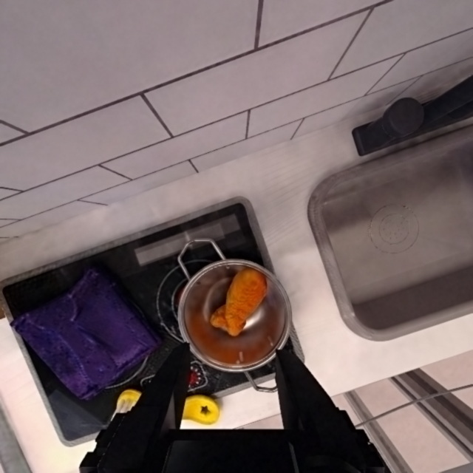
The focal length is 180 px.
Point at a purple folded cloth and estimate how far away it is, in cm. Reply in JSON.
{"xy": [80, 346], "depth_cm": 18.0}
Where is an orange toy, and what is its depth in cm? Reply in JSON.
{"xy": [247, 298], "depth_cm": 14.7}
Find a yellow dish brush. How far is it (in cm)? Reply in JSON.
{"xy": [202, 417], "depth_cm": 18.8}
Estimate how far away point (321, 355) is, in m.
0.194
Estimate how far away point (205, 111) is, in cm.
9.8
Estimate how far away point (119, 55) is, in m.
0.058
